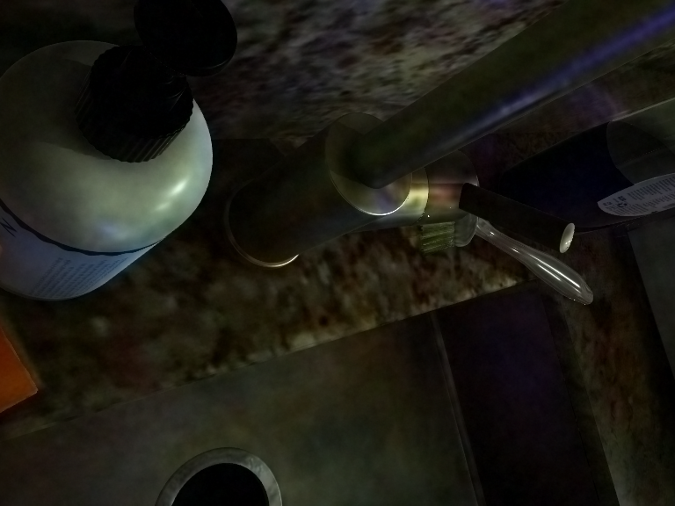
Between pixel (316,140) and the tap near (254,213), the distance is 0.062 metres.
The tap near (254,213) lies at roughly 0.295 metres from the camera.
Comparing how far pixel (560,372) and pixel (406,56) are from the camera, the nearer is pixel (406,56).
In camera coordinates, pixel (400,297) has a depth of 0.384 metres.
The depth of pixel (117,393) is 0.276 metres.
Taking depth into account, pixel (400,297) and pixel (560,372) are 0.200 metres apart.
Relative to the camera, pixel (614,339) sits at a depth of 0.514 metres.
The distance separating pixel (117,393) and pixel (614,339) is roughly 0.426 metres.
